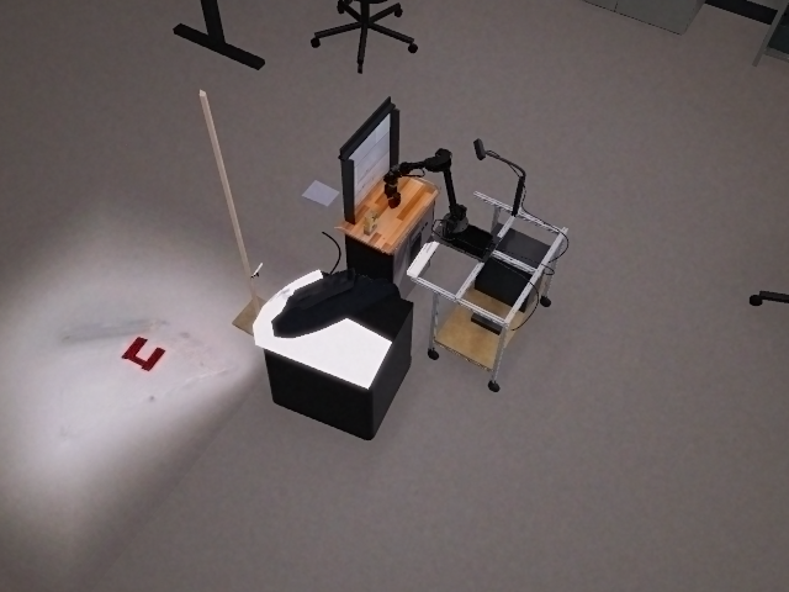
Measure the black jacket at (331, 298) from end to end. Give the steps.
Real span ≈ 46.1 cm
Edges: (272, 324), (383, 277)
Span in the image = √((383 − 272)² + (324 − 277)²) = 121 px
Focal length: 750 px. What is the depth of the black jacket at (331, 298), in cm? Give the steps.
Distance = focal length × real span ÷ span in the image = 750 × 46.1 ÷ 121 = 285.7 cm
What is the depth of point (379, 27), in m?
4.497
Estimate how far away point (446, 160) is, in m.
2.717
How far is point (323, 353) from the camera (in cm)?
278.1
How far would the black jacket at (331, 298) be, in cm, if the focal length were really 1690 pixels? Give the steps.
Distance = focal length × real span ÷ span in the image = 1690 × 46.1 ÷ 121 = 643.9 cm
